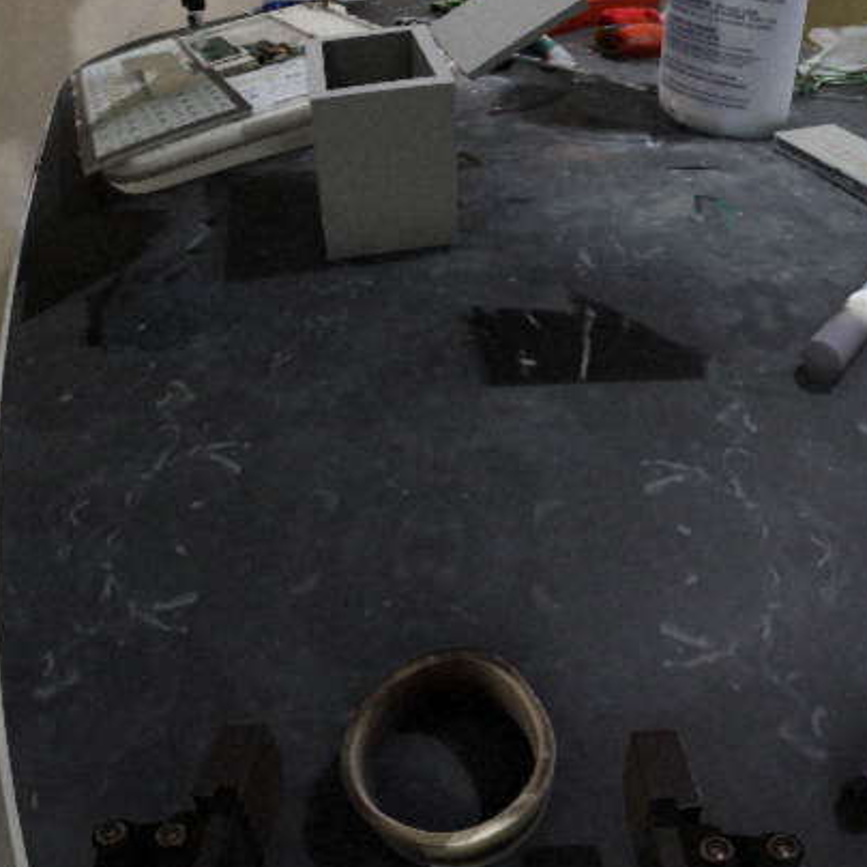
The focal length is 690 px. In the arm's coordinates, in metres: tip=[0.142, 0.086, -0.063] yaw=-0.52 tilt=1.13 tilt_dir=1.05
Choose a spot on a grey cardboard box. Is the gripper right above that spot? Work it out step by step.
Grey cardboard box: at (370, 101)
Spot straight below the gripper: (456, 795)
Error right in the image ≈ -0.034 m
Error up in the image ≈ 0.205 m
Image right, in the arm's axes = (cos(yaw), sin(yaw)) = (cos(-0.52), sin(-0.52)) = (0.868, -0.497)
Image up, in the arm's axes = (-sin(yaw), cos(yaw)) = (0.497, 0.868)
Move = error right · image right + error up · image up = -0.034 · (0.868, -0.497) + 0.205 · (0.497, 0.868) = (0.072, 0.195) m
Goal = tip + move = (0.142, 0.086) + (0.072, 0.195) = (0.214, 0.281) m
Distance to move = √(0.072² + 0.195²) = 0.208 m
Lined up (within 0.02 m)? 0.208 ≥ 0.02, so no
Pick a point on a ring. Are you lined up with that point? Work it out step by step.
Ring: at (490, 679)
Spot straight below the gripper: (456, 795)
Error right in the image ≈ 0.007 m
Error up in the image ≈ 0.021 m
Image right, in the arm's axes = (cos(yaw), sin(yaw)) = (cos(-0.52), sin(-0.52)) = (0.868, -0.497)
Image up, in the arm's axes = (-sin(yaw), cos(yaw)) = (0.497, 0.868)
Move = error right · image right + error up · image up = 0.007 · (0.868, -0.497) + 0.021 · (0.497, 0.868) = (0.017, 0.015) m
Goal = tip + move = (0.142, 0.086) + (0.017, 0.015) = (0.159, 0.101) m
Distance to move = √(0.017² + 0.015²) = 0.023 m
Lined up (within 0.02 m)? 0.023 ≥ 0.02, so no
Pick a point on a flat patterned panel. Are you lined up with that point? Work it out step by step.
Flat patterned panel: at (134, 91)
Spot straight below the gripper: (456, 795)
Error right in the image ≈ -0.220 m
Error up in the image ≈ 0.372 m
Image right, in the arm's axes = (cos(yaw), sin(yaw)) = (cos(-0.52), sin(-0.52)) = (0.868, -0.497)
Image up, in the arm's axes = (-sin(yaw), cos(yaw)) = (0.497, 0.868)
Move = error right · image right + error up · image up = -0.220 · (0.868, -0.497) + 0.372 · (0.497, 0.868) = (-0.006, 0.432) m
Goal = tip + move = (0.142, 0.086) + (-0.006, 0.432) = (0.136, 0.518) m
Distance to move = √((-0.006)² + 0.432²) = 0.432 m
Lined up (within 0.02 m)? 0.432 ≥ 0.02, so no
